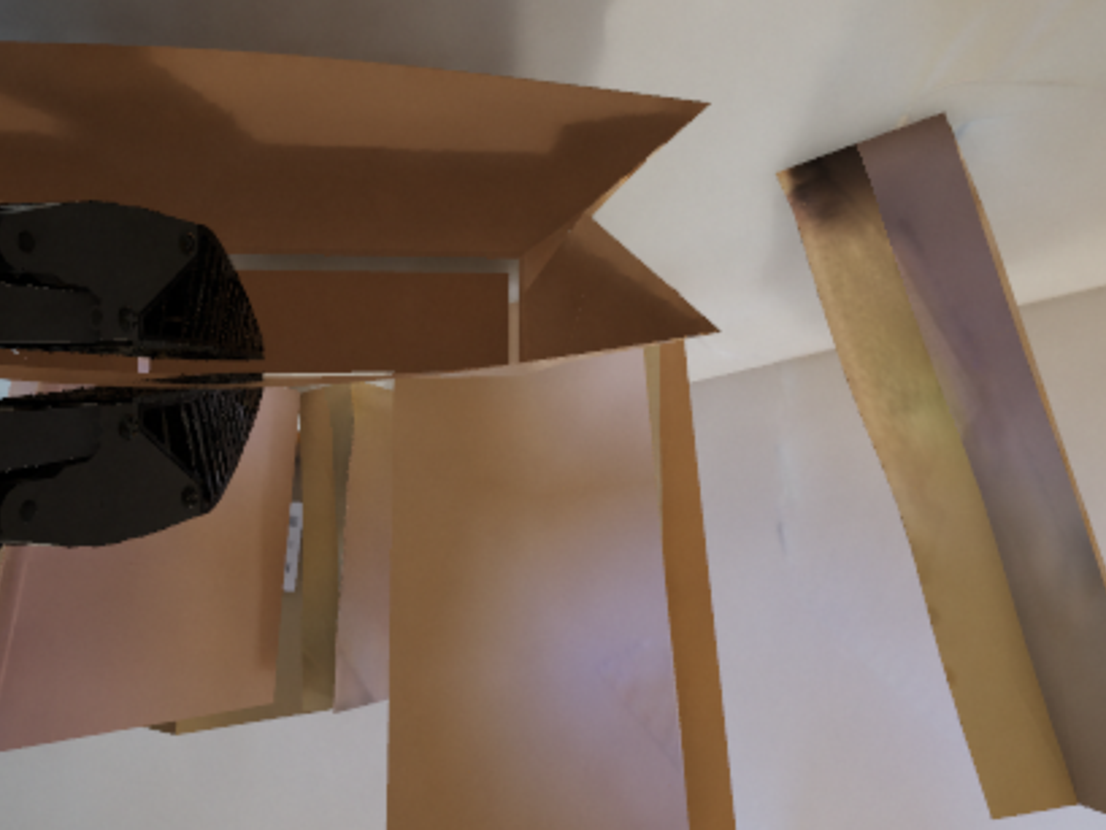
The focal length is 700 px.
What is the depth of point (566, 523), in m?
0.418
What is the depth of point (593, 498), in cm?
41.1
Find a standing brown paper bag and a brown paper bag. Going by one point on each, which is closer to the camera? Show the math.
Standing brown paper bag: at (942, 398), depth ≈ 29.8 cm
Brown paper bag: at (528, 542), depth ≈ 43.0 cm
Depths: 29.8 < 43.0
Closer: standing brown paper bag
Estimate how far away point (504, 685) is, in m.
0.417
